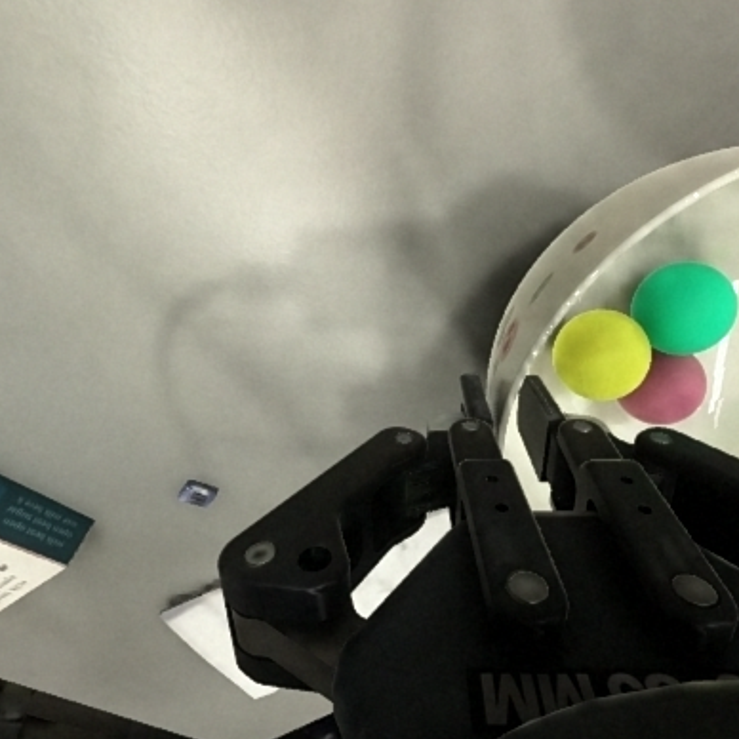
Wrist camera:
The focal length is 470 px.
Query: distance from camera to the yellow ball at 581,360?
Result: Roughly 7.1 inches from the viewpoint.
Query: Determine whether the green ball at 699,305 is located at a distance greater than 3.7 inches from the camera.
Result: Yes
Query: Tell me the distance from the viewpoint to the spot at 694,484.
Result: 4.4 inches or so.
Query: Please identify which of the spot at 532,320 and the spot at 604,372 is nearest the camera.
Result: It's the spot at 532,320.
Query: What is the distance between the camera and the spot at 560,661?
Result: The depth is 2.6 inches.
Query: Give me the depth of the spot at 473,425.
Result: It's roughly 4.8 inches from the lens.
